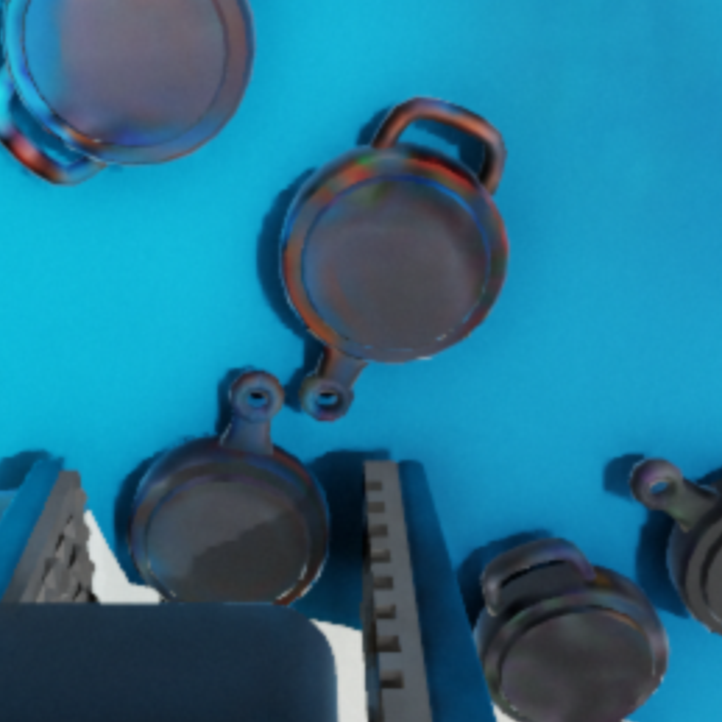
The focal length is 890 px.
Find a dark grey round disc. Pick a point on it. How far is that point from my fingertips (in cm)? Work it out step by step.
Where the fingertips would meet: pixel (231, 540), depth ≈ 11.4 cm
Dark grey round disc: pixel (266, 533), depth ≈ 11.2 cm
Ahead = object depth - fingertip depth = 11.2 - 11.4 = -0.2 cm
Right of the fingertips ≈ 0.4 cm
Down from the fingertips ≈ -0.1 cm
Total distance = sqrt(ahead^2 + right^2 + down^2) = sqrt((-0.2)^2 + 0.4^2 + (-0.1)^2) = 0.5 cm
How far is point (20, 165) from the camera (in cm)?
10.3
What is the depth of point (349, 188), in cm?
9.6
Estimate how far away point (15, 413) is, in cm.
11.5
